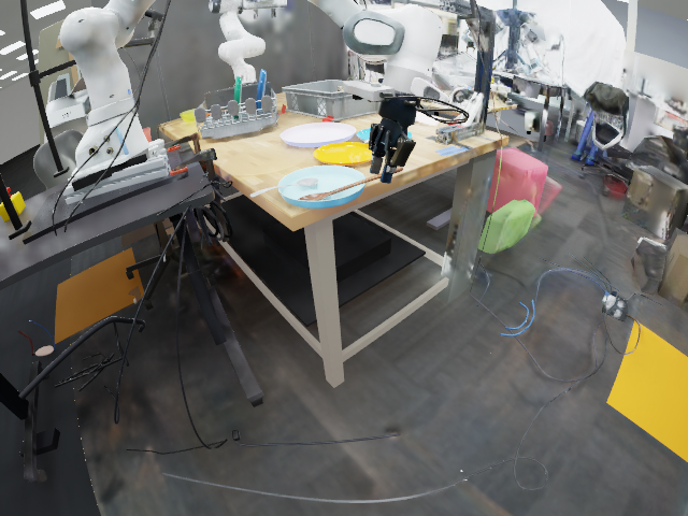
Question: the camera and the yellow orange plate seen at (347,155) less than 73 inches apart? Yes or no?
Answer: yes

Question: The grey dish rack seen at (217,116) vs the brown wooden utensil seen at (312,196): is the first one farther from the camera? Yes or no?
Answer: yes

Question: Depth of the pale plate seen at (321,130) from the viewer?
Answer: 42.0 inches

Question: distance camera pixel (398,160)
Answer: 22.9 inches

Question: How far is pixel (91,167) from me, looking through this camera?
Answer: 23.6 inches

